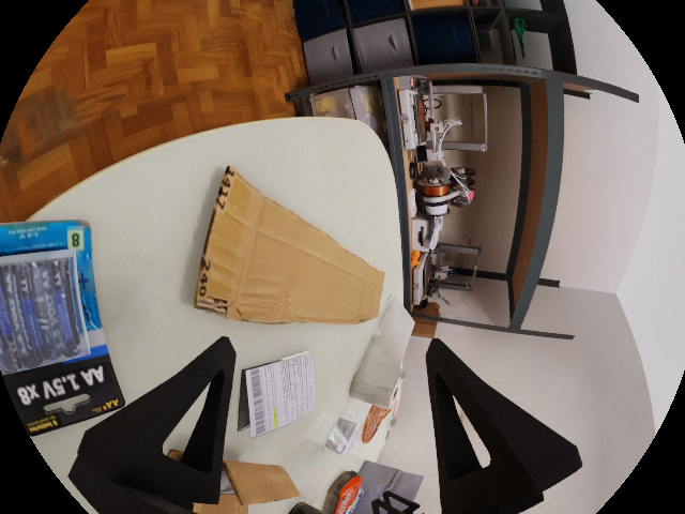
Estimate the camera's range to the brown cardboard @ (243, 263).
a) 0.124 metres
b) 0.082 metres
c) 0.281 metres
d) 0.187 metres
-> d) 0.187 metres
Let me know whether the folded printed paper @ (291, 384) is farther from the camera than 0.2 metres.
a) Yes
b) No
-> a) Yes
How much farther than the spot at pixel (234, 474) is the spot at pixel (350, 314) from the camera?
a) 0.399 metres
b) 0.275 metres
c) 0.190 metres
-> b) 0.275 metres
